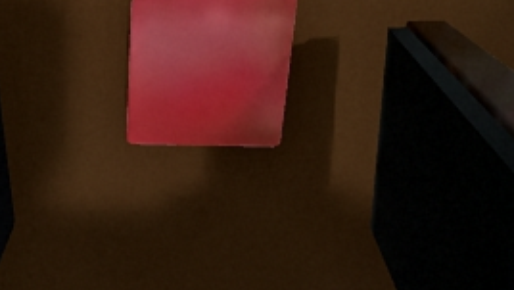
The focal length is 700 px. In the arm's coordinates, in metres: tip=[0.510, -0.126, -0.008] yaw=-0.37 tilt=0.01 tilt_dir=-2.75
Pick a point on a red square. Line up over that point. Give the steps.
Red square: pixel (219, 45)
Where the gripper would land: (189, 62)
Error right in the picture ≈ 0.004 m
Error up in the picture ≈ 0.003 m
Picture right, in the arm's axes = (cos(yaw), sin(yaw)) = (cos(-0.37), sin(-0.37)) = (0.932, -0.362)
Picture up, in the arm's axes = (-sin(yaw), cos(yaw)) = (0.362, 0.932)
Move = error right × picture right + error up × picture up = 0.004 × (0.932, -0.362) + 0.003 × (0.362, 0.932) = (0.005, 0.001) m
Goal = tip + move = (0.510, -0.126) + (0.005, 0.001) = (0.515, -0.125) m
Length of the move = √(0.005² + 0.001²) = 0.005 m
Already lined up (within 0.02 m)? 0.005 < 0.02, so yes
